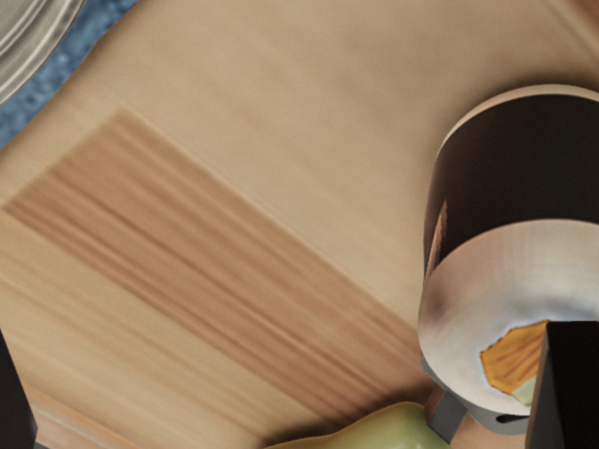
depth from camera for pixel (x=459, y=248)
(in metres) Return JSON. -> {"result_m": 0.142}
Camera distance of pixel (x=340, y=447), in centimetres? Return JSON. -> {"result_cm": 20.4}
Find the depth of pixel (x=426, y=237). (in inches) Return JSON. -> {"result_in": 6.1}
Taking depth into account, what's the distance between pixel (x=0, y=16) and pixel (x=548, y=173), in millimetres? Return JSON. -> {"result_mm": 70}
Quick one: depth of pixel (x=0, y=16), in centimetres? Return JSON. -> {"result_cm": 12.1}
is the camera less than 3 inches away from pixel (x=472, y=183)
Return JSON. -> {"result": false}
